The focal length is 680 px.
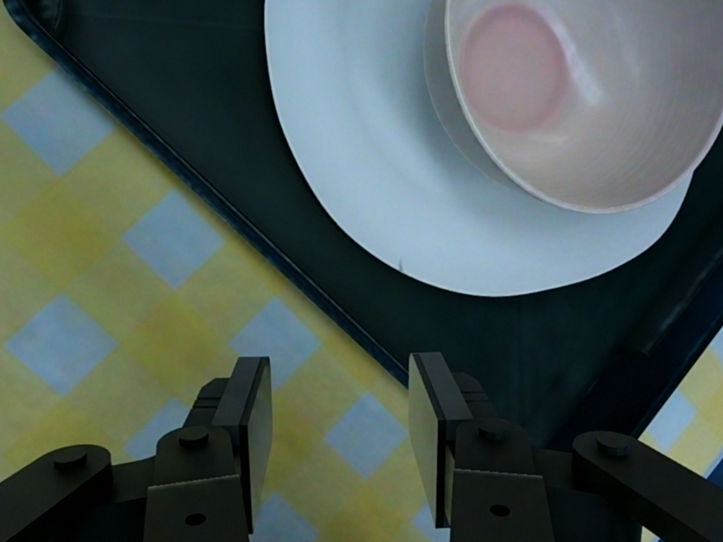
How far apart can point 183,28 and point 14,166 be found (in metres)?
0.075

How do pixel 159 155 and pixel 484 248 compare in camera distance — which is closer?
pixel 159 155

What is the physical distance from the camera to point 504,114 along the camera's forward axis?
0.274 metres

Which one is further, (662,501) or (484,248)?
(484,248)

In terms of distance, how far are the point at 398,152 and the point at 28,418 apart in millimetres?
166

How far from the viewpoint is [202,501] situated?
8.7 cm

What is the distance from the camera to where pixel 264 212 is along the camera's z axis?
0.251 m

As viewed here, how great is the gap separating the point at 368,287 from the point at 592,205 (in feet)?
0.293

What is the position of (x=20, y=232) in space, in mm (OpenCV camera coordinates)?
(-116, -13, 229)

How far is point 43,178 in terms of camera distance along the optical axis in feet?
0.755

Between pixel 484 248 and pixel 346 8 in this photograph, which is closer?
pixel 346 8

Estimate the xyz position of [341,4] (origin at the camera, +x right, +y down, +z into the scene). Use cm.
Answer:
(-0.8, -9.9, 24.8)

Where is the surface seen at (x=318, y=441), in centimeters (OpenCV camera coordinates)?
(-1.7, 6.9, 27.2)

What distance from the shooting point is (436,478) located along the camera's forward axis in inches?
4.89

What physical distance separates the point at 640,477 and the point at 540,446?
0.208m

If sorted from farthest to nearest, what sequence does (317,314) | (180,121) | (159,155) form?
(317,314)
(180,121)
(159,155)

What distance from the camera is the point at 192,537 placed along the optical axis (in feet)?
0.261

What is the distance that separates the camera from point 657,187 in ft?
0.786

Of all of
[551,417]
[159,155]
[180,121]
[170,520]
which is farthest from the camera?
[551,417]

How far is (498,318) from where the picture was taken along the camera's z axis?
29.0 cm

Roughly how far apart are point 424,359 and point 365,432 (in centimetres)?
13.7

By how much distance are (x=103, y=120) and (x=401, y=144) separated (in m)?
0.110

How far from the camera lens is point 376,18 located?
0.842ft
